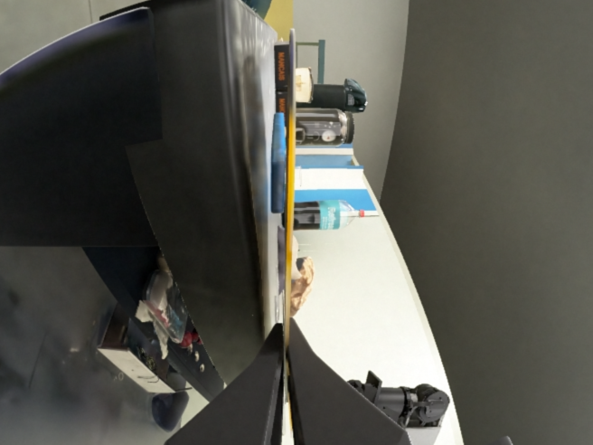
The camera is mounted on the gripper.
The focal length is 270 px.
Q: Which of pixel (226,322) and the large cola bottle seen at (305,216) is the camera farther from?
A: large cola bottle seen at (305,216)
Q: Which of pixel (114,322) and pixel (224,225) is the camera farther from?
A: pixel (114,322)
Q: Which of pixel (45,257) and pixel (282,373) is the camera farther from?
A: pixel (45,257)
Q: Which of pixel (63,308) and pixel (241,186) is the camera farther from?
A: pixel (63,308)
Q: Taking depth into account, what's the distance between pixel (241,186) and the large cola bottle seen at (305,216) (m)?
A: 0.920
